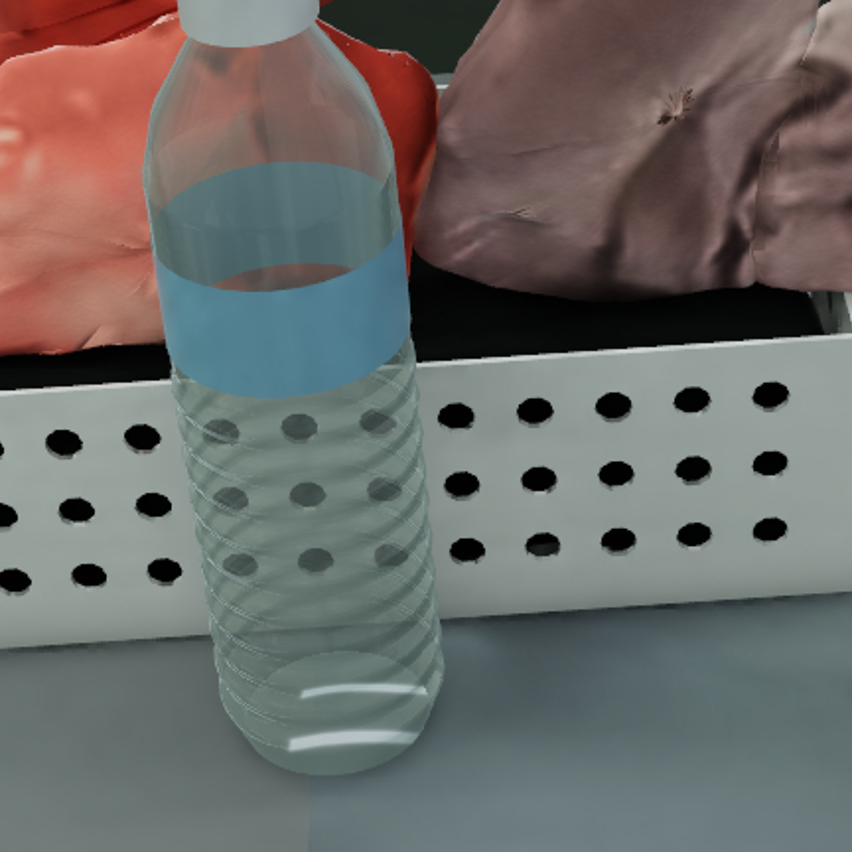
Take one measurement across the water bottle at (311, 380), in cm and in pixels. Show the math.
Physical size ≈ 5.6 cm
Edge pixels: (173, 398), (415, 368)
Apparent size = √((415 − 173)² + (398 − 368)²) = 244 px
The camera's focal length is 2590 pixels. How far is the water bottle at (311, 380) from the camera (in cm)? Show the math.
Distance from the camera = focal length × physical size ÷ apparent size = 2590 × 5.6 ÷ 244 = 59.4 cm
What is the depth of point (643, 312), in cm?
66.9
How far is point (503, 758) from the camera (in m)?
0.652
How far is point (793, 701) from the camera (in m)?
0.663
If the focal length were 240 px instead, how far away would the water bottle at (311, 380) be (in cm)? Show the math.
Distance from the camera = focal length × physical size ÷ apparent size = 240 × 5.6 ÷ 244 = 5.5 cm
